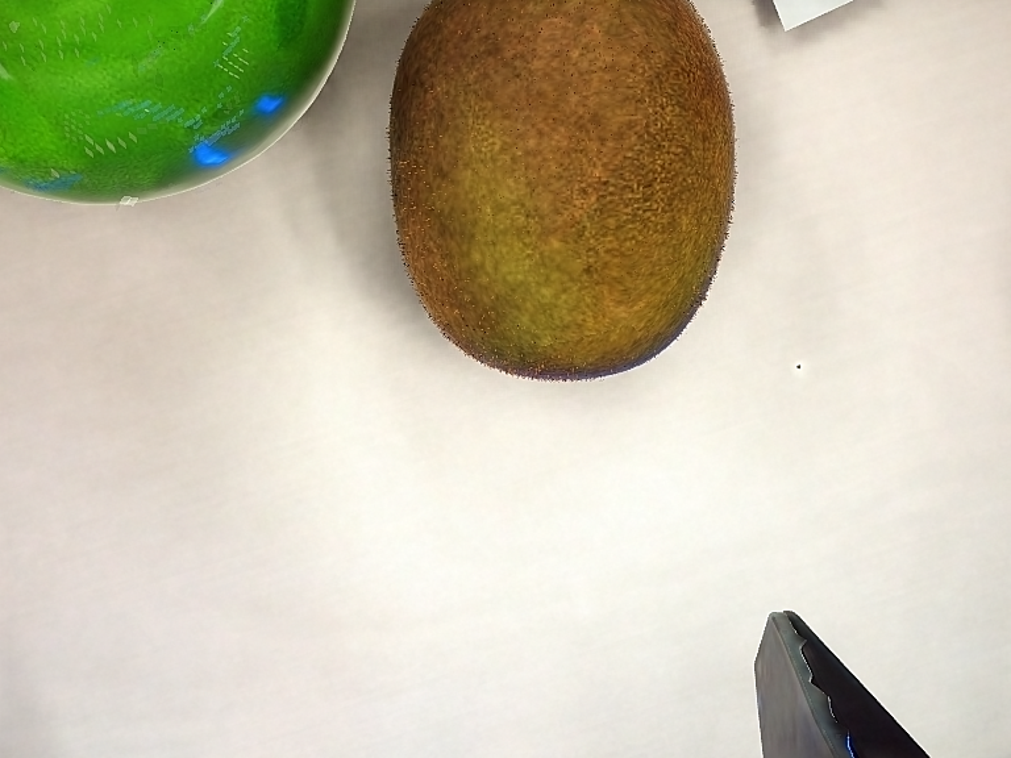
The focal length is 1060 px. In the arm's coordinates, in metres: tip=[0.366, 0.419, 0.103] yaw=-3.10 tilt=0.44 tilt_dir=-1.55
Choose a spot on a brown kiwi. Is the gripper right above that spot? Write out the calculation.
Brown kiwi: pixel (552, 261)
Where the gripper would land: (387, 412)
Offset right in the picture ≈ 0.025 m
Offset up in the picture ≈ 0.034 m
Picture right, in the arm's axes = (cos(yaw), sin(yaw)) = (cos(-3.10), sin(-3.10)) = (-0.999, -0.042)
Picture up, in the arm's axes = (-sin(yaw), cos(yaw)) = (0.042, -0.999)
Move = offset right × picture right + offset up × picture up = 0.025 × (-0.999, -0.042) + 0.034 × (0.042, -0.999) = (-0.024, -0.035) m
Target = tip + move = (0.366, 0.419) + (-0.024, -0.035) = (0.342, 0.384) m
Length of the move = √((-0.024)² + (-0.035)²) = 0.042 m
Lined up (within 0.02 m)? 0.042 ≥ 0.02, so no
